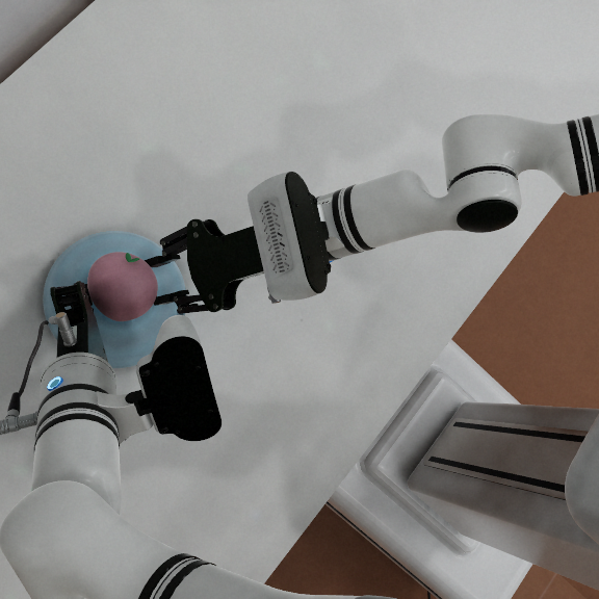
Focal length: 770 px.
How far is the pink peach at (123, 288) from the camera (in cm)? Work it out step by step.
Real size ~ 6.7 cm
Endpoints: (106, 253), (138, 317)
Size in pixels = sqrt((138 - 106)**2 + (317 - 253)**2) = 72 px
Distance = focal length * real size / size in pixels = 770 * 6.7 / 72 = 71.7 cm
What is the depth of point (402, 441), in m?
1.38
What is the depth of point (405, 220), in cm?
63.0
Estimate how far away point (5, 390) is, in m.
0.80
